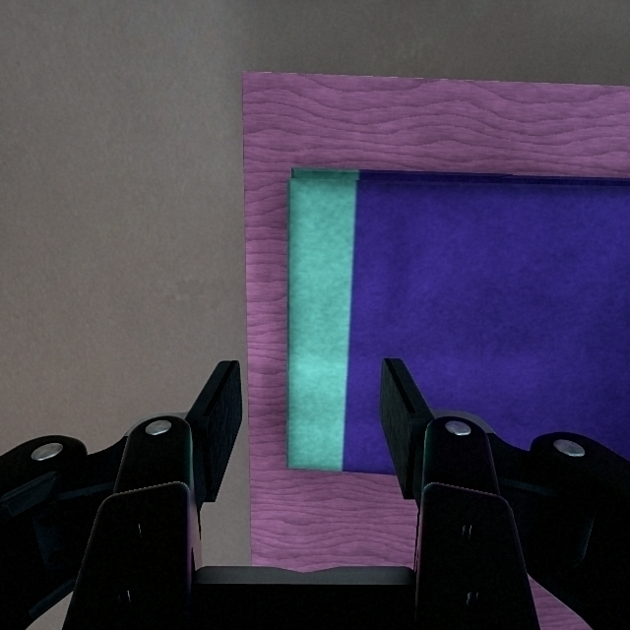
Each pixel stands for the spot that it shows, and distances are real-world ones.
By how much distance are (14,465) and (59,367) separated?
21.3cm

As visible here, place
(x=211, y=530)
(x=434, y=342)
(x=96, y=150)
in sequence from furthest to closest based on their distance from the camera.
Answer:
(x=211, y=530)
(x=96, y=150)
(x=434, y=342)

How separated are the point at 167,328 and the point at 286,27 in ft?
0.595

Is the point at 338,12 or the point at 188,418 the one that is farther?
the point at 338,12

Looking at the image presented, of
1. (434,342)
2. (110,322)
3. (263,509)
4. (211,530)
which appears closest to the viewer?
(434,342)

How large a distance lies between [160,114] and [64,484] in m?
0.201

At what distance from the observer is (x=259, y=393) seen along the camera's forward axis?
0.166 metres

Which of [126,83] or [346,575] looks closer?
[346,575]

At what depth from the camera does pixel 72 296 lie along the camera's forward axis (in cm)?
23.3

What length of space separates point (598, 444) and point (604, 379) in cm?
10.9

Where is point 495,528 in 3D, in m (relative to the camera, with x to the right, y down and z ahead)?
(0.023, 0.027, 0.047)

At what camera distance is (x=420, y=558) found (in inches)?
1.76

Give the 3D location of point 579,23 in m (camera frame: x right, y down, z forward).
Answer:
(0.137, -0.152, 0.197)

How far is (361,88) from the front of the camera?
134 mm

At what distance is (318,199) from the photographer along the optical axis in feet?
0.444

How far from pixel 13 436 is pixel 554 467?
0.321 meters

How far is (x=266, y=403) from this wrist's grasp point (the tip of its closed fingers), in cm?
5.1

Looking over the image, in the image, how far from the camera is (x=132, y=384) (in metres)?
0.250

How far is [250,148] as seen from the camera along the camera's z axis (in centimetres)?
13.9

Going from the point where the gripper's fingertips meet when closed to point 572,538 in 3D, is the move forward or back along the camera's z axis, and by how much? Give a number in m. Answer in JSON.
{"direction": "back", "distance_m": 0.057}

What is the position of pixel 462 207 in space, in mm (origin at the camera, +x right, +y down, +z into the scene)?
(53, -39, 137)

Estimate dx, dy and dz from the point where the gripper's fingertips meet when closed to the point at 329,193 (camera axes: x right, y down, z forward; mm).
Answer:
(6, -66, 11)

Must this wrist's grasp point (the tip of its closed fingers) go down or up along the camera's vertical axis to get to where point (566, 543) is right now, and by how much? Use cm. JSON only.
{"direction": "down", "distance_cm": 1.8}

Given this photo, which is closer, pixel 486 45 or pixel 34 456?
pixel 34 456

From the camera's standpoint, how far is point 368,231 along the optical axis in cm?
13.9

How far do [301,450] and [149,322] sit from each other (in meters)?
0.135

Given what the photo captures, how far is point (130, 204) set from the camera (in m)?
0.219
